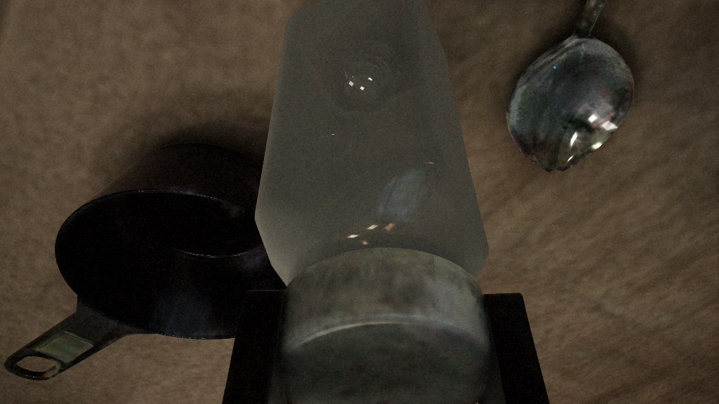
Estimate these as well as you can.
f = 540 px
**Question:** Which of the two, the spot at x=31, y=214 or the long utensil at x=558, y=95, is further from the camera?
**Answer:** the spot at x=31, y=214

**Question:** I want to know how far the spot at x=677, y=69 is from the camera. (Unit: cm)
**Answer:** 17.7 cm

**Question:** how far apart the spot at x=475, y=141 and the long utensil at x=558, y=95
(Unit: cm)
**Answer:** 3.3 cm

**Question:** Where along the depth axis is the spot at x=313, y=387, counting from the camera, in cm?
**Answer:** 9.7 cm

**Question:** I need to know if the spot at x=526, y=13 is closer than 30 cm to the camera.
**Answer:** yes

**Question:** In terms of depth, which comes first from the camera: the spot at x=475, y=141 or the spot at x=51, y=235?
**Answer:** the spot at x=475, y=141

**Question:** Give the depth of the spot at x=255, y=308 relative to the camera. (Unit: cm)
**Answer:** 9.6 cm

